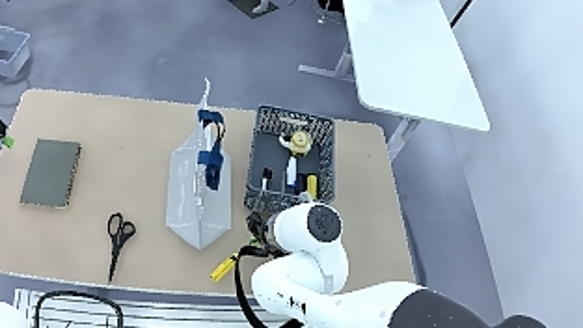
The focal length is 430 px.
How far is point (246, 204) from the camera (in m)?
1.14
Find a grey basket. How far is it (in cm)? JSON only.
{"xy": [261, 150], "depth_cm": 128.9}
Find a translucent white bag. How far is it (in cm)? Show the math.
Location: (209, 183)
Edges: (198, 106), (198, 249)
Size in the image = 249 − 106 = 143 px
Real size ≈ 34.1 cm
Distance = focal length × real size ÷ size in the image = 430 × 34.1 ÷ 143 = 102.5 cm
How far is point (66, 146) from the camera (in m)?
1.06
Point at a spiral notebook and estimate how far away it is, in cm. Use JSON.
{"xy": [49, 168], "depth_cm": 100.6}
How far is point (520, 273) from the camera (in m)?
2.17
